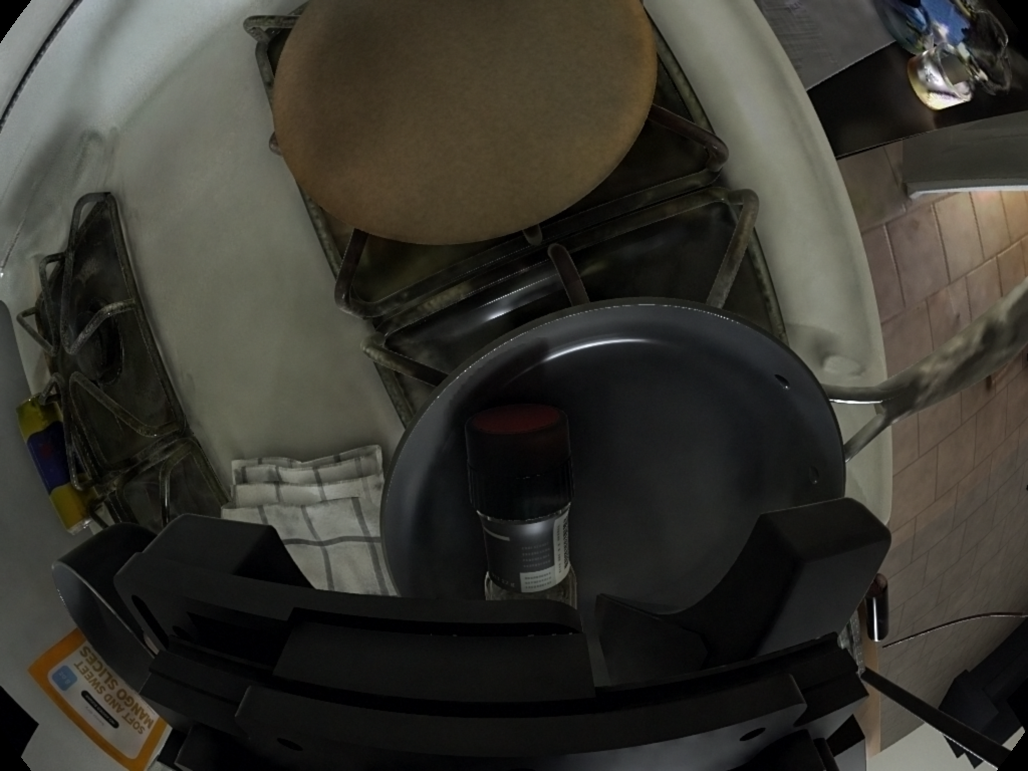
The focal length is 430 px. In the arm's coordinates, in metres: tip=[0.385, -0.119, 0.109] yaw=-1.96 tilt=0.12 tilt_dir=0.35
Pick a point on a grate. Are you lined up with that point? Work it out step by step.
Grate: pixel (173, 429)
Going straight down, the gripper lands at: (522, 574)
Offset right in the image ≈ -0.258 m
Offset up in the image ≈ 0.030 m
Image right, in the arm's axes = (cos(yaw), sin(yaw)) = (cos(-1.96), sin(-1.96)) = (-0.379, -0.925)
Image up, in the arm's axes = (-sin(yaw), cos(yaw)) = (0.925, -0.379)
Move = offset right * image right + offset up * image up = -0.258 * (-0.379, -0.925) + 0.030 * (0.925, -0.379) = (0.126, 0.227) m
Goal = tip + move = (0.385, -0.119) + (0.126, 0.227) = (0.511, 0.108) m
Length of the move = sqrt(0.126^2 + 0.227^2) = 0.260 m
Lined up (within 0.02 m)? 0.260 >= 0.02, so no
